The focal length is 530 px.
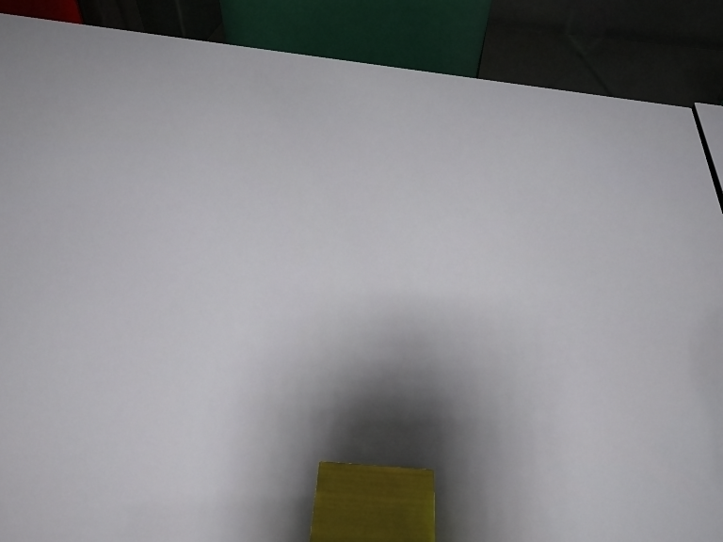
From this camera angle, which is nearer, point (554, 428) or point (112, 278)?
point (554, 428)

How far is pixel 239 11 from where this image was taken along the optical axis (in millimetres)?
935

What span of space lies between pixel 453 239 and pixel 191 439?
0.725 feet

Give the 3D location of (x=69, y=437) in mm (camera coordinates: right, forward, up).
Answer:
(-159, 286, -90)

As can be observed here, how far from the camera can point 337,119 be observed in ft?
1.590

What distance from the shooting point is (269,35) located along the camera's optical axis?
96.3 cm

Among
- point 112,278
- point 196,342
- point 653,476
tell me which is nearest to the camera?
point 653,476

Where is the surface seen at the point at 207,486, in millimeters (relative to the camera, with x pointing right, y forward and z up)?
(-79, 270, -111)

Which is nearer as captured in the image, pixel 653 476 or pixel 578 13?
pixel 653 476

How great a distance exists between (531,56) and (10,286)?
1.237 m

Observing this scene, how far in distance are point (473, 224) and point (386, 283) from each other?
8.9 centimetres

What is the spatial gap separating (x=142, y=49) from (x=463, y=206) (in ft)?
1.296

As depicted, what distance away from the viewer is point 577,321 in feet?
1.119

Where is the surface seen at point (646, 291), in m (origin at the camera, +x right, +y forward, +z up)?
(0.194, 0.358, -0.014)

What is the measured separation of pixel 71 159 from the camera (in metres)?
0.440

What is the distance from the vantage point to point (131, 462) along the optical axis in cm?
27.8

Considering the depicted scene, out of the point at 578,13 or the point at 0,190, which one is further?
the point at 578,13

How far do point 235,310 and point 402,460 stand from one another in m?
0.142

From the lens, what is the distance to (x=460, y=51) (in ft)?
2.908

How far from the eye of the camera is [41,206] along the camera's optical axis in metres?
0.403

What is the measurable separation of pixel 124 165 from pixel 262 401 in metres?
0.253

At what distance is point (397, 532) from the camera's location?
21.1 cm

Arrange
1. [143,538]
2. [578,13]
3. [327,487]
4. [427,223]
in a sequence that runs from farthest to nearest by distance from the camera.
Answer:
[578,13] > [427,223] > [143,538] > [327,487]
